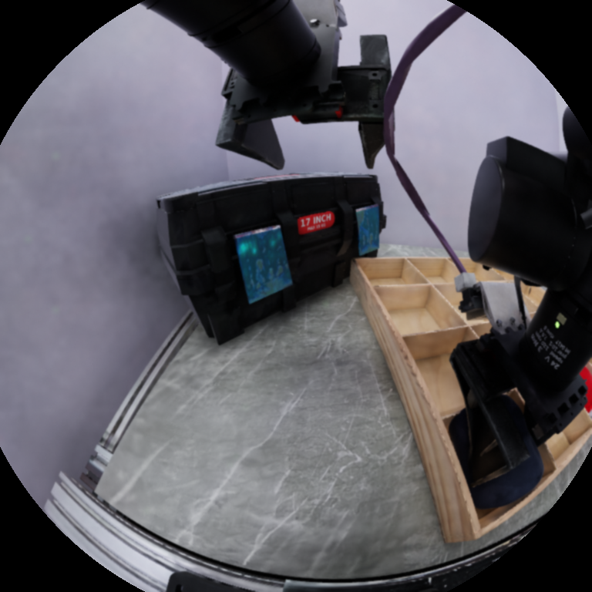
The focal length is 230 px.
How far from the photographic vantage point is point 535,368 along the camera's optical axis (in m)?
0.08

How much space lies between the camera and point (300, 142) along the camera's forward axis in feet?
1.71

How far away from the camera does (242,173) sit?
0.58 metres

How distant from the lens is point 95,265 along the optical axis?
227 millimetres

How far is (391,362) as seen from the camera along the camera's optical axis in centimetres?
25.2

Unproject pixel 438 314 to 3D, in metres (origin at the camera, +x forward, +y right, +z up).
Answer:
(0.313, 0.226, -0.029)

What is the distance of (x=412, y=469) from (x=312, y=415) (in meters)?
0.12

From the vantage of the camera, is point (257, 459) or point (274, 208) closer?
point (257, 459)

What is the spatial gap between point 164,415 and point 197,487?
97 mm

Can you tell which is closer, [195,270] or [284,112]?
[284,112]

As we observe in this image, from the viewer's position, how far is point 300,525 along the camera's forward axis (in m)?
0.12

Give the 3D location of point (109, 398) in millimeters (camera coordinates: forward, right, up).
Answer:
(231, -270, -149)

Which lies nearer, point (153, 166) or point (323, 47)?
point (323, 47)

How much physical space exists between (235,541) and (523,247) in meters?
0.27

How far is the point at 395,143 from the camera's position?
1.570ft

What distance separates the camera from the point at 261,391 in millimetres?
247

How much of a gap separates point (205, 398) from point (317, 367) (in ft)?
0.47
